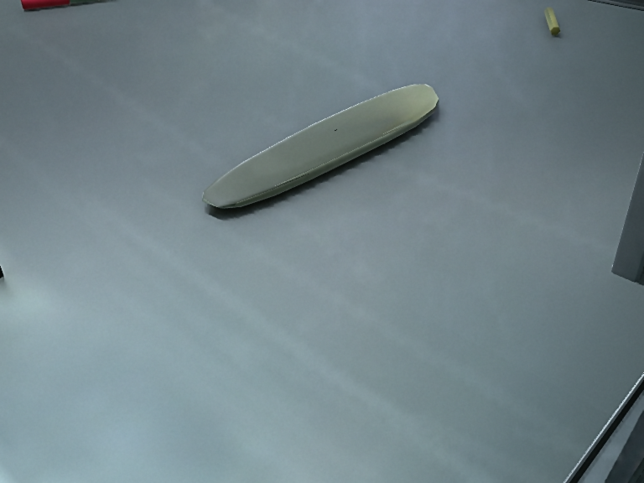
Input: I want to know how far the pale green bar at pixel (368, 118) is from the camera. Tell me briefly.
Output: Depth: 358 mm.
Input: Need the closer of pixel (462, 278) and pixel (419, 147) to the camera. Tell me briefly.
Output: Pixel (462, 278) is the nearer one.
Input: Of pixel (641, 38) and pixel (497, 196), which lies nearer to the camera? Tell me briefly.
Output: Pixel (497, 196), by the look of it.
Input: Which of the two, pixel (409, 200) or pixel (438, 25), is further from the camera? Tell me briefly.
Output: Pixel (438, 25).
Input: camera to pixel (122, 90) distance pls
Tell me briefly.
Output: The camera is 418 mm from pixel (122, 90).
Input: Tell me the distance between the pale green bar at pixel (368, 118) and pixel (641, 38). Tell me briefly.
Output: It comes to 235 mm.
